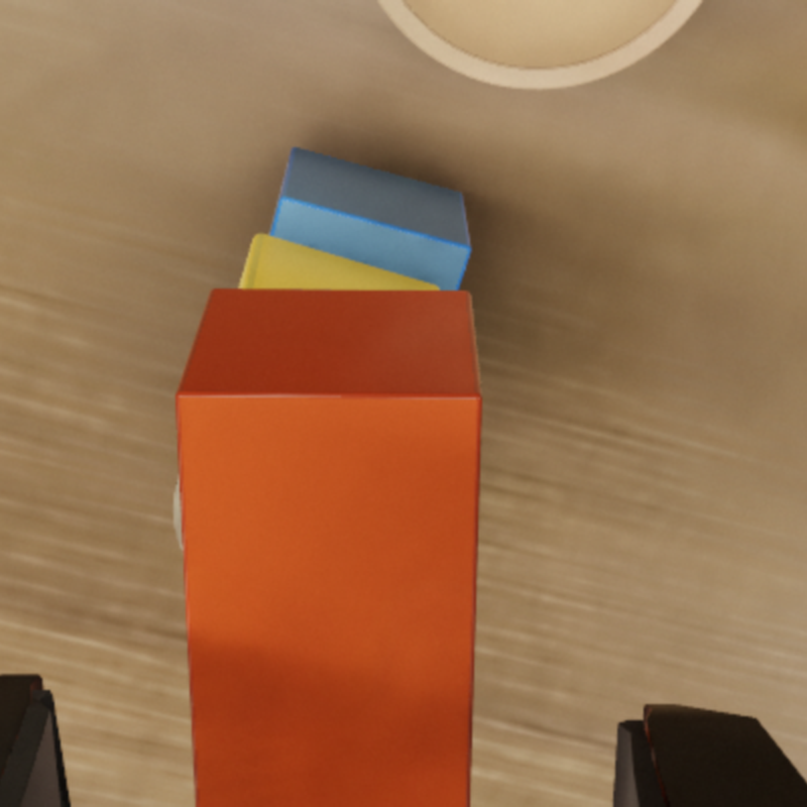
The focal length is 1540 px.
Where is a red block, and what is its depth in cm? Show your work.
Position in the image: (354, 404)
Opposite edges: (183, 547), (477, 547)
Apparent span = 477 - 183 = 294 px
Physical span ~ 2.9 cm
Distance = focal length * physical span / apparent span = 1540 * 2.9 / 294 = 15.2 cm
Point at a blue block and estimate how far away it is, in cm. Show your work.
Position in the image: (348, 214)
Opposite edges: (280, 187), (469, 247)
Apparent span = sqrt((469 - 280)**2 + (247 - 187)**2) = 198 px
Physical span ~ 3.0 cm
Distance = focal length * physical span / apparent span = 1540 * 3.0 / 198 = 23.3 cm
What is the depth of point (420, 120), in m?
0.253
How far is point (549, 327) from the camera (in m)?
0.268
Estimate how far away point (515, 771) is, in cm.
30.7
